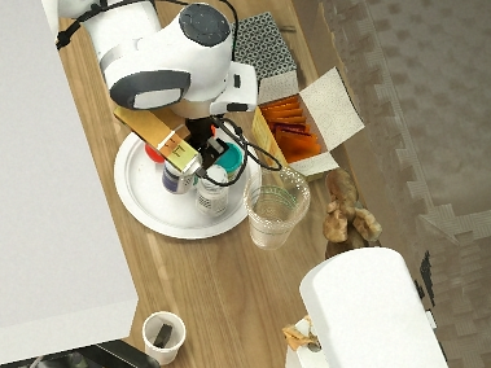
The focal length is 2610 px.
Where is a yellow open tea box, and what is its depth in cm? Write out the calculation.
Pixel: (333, 110)
Edges: (282, 73), (327, 169)
Span in the image = sqrt((327 - 282)^2 + (169 - 73)^2) = 106 px
Actual span: about 16.6 cm
Depth = focal length * actual span / span in the image = 2610 * 16.6 / 106 = 408.7 cm
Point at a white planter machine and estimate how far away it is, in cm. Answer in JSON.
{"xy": [365, 318], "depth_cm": 347.1}
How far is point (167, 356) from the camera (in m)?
3.741
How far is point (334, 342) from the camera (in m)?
3.457
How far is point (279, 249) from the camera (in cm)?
386.4
